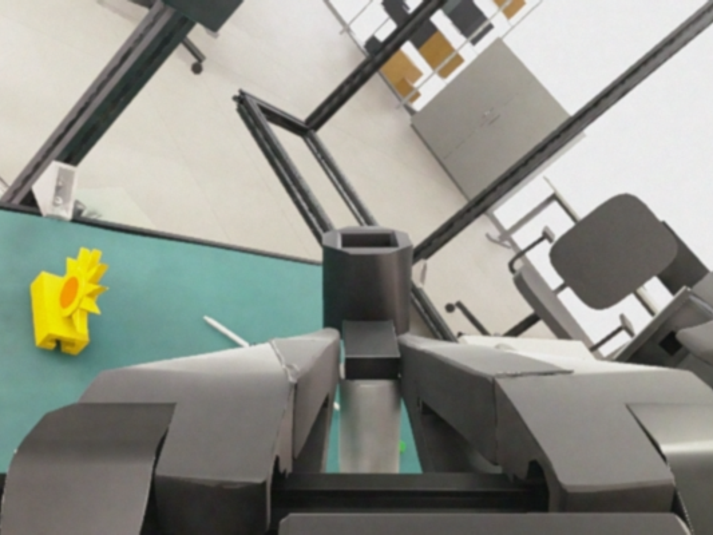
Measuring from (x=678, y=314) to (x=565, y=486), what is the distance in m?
0.356

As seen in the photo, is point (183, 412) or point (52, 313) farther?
point (52, 313)

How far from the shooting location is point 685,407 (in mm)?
76

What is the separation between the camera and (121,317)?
1.501ft

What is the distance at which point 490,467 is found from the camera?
12.3cm

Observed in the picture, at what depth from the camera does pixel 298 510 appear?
2.88 inches

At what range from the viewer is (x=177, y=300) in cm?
52.1

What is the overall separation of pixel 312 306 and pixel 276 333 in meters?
0.097

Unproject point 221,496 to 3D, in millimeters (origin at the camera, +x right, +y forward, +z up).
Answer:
(-13, 63, -22)

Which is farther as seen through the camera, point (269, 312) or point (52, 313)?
point (269, 312)

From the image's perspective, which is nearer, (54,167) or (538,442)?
(538,442)

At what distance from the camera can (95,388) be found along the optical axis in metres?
0.078

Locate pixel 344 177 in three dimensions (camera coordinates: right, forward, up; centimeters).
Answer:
(-1.9, 102.8, 13.9)

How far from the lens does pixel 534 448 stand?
7.0 cm

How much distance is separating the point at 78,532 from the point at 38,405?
33.8cm

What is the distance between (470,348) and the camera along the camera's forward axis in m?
0.119

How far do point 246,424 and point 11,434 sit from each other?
32.0 cm

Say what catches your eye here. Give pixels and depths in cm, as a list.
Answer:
- yellow spiky block [70, 321]: 39.8 cm
- crank [371, 260]: 15.6 cm
